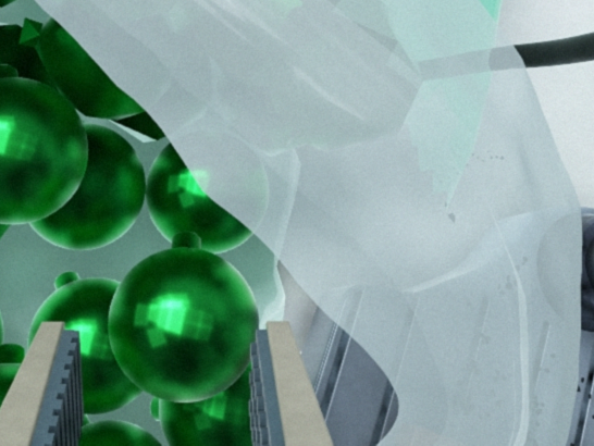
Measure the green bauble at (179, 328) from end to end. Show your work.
Actual size ≈ 3.7 cm
Edges: (129, 379), (237, 270)
Apparent size = √((237 − 129)² + (379 − 270)²) = 153 px
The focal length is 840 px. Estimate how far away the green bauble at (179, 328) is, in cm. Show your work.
Distance from the camera = focal length × actual size / apparent size = 840 × 3.7 / 153 = 20.3 cm
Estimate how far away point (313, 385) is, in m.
0.25
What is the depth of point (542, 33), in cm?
32.7
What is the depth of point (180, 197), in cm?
24.5
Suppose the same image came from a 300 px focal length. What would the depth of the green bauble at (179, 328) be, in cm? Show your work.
Distance from the camera = focal length × actual size / apparent size = 300 × 3.7 / 153 = 7.3 cm
